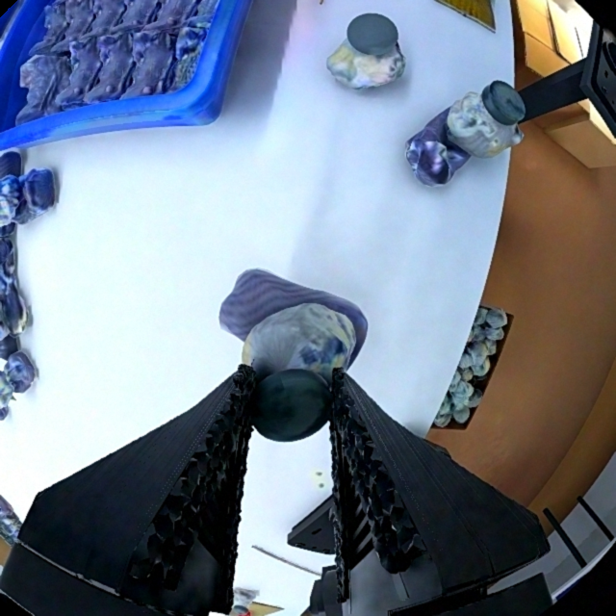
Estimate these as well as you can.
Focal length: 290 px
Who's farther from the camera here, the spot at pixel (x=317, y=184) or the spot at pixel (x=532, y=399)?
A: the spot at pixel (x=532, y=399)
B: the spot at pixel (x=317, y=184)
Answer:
A
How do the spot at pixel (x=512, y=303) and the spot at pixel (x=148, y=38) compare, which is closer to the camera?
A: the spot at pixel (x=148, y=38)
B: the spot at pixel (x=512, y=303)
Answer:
A
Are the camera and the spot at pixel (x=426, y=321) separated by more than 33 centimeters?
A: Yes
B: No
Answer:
B
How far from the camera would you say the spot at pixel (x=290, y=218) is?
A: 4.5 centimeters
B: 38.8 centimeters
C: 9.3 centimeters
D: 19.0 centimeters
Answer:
D
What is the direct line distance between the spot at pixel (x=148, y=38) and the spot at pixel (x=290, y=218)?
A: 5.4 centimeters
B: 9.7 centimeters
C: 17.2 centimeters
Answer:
C
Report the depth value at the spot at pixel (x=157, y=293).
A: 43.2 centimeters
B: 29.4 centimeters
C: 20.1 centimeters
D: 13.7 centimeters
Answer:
C
